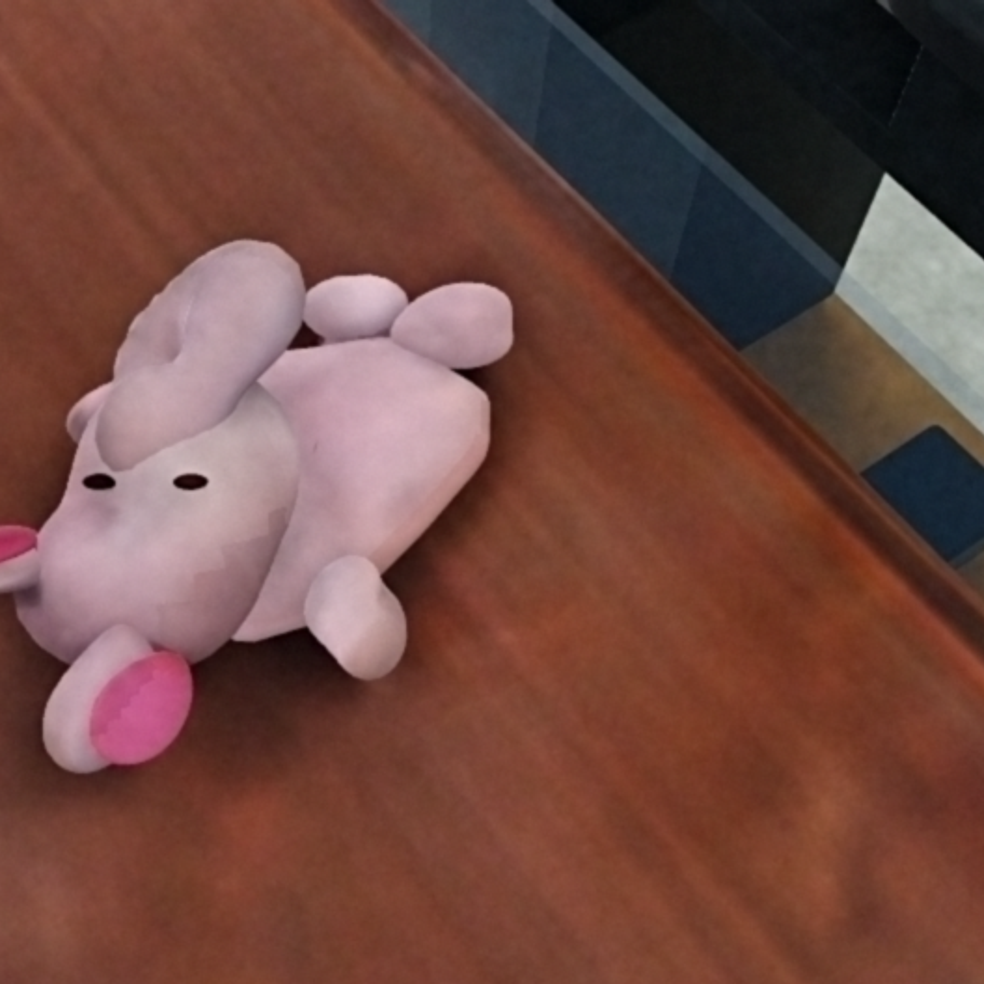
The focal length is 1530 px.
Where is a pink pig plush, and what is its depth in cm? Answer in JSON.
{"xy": [293, 453], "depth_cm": 17.9}
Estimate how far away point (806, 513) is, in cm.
20.3
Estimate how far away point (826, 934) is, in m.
0.175
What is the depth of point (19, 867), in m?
0.179
